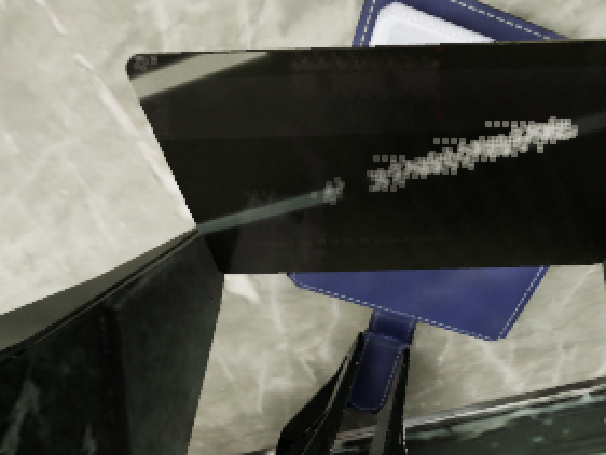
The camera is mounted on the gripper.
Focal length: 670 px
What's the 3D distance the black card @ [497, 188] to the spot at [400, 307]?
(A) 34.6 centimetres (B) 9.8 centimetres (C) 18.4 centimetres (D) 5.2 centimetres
C

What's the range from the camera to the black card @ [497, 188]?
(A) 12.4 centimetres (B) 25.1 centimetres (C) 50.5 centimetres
A

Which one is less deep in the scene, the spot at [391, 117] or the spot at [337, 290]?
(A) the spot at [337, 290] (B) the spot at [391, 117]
B

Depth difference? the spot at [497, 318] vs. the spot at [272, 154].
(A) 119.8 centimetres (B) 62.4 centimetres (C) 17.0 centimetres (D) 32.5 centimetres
C

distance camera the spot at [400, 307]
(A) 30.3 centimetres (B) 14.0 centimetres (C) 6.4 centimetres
A

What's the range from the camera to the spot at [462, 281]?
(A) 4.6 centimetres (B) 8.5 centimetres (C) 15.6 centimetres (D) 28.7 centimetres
D

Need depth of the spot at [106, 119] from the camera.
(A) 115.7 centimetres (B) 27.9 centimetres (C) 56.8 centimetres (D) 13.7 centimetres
B

